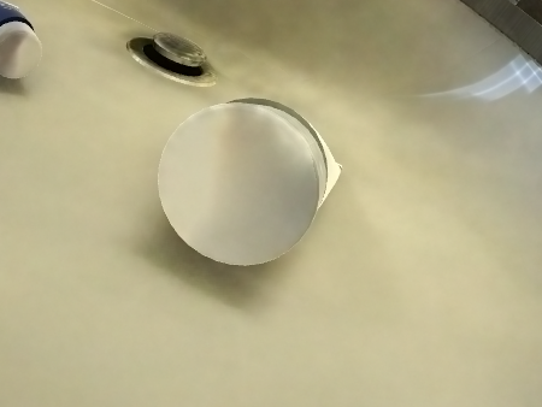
Depth-wise, of the spot at 259,329 and the spot at 376,83, the nearer is the spot at 259,329.
In the depth comparison of the spot at 107,276 and the spot at 257,66, the closer one is the spot at 107,276.
The spot at 353,393 sits 7cm from the camera.
Between the spot at 269,23 and the spot at 493,211, the lens is nearest to the spot at 493,211.
